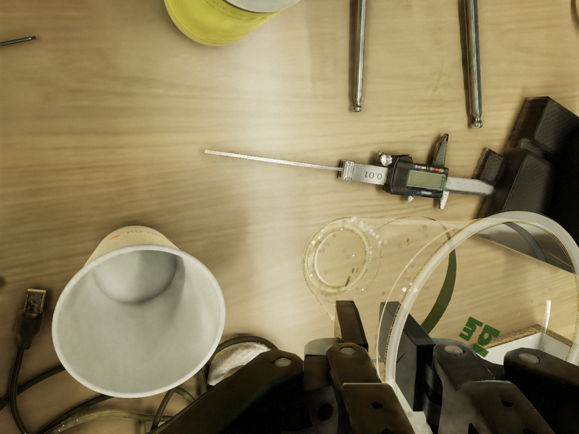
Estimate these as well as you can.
<question>Compute the norm of the vector from the white cup near (106, 341) to pixel (176, 97).
1) 5.5 centimetres 2) 9.8 centimetres 3) 17.5 centimetres</question>
<answer>3</answer>
<question>With the white cup near (106, 341) as zero, what's the depth of pixel (555, 211)?
1) 7.6 centimetres 2) 3.5 centimetres 3) 35.7 centimetres 4) 16.5 centimetres</question>
<answer>4</answer>
<question>Which is farther out, pixel (564, 410) or pixel (361, 90)?
1) pixel (361, 90) 2) pixel (564, 410)</question>
<answer>1</answer>
<question>Let me know the depth of pixel (176, 97).
1) 32.2 centimetres 2) 48.5 centimetres</question>
<answer>1</answer>
<question>Guess how far pixel (105, 226) is from the lens.
1) 32.3 centimetres 2) 16.0 centimetres</question>
<answer>1</answer>
